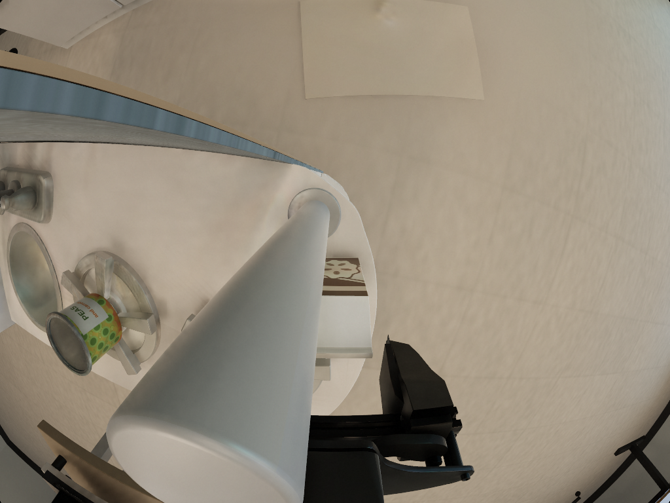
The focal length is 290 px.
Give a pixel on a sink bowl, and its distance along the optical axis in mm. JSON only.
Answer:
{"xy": [30, 268], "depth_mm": 269}

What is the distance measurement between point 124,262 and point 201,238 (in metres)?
0.094

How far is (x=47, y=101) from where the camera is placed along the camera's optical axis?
17 millimetres

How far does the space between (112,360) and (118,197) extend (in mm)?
204

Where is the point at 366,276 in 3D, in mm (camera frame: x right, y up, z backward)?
(26, -20, -231)

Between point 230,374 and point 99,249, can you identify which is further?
point 99,249

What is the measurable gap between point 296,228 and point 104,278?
235 millimetres

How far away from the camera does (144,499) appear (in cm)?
22.4

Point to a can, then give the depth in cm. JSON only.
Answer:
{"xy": [95, 327], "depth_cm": 18.7}

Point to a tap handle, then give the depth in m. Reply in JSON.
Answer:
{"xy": [25, 200], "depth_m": 0.179}

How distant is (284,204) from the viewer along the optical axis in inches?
8.51

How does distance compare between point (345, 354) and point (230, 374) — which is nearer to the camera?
point (230, 374)

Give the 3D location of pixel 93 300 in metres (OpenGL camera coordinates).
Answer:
(-0.230, -0.047, -0.204)

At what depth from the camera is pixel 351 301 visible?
151 mm

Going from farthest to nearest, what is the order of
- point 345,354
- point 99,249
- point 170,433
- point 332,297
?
point 99,249, point 332,297, point 345,354, point 170,433

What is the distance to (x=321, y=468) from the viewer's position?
0.048 meters

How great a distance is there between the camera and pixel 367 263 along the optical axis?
0.748 feet

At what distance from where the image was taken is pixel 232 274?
231mm

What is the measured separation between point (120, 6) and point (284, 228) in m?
1.077

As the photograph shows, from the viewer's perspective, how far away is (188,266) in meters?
0.230
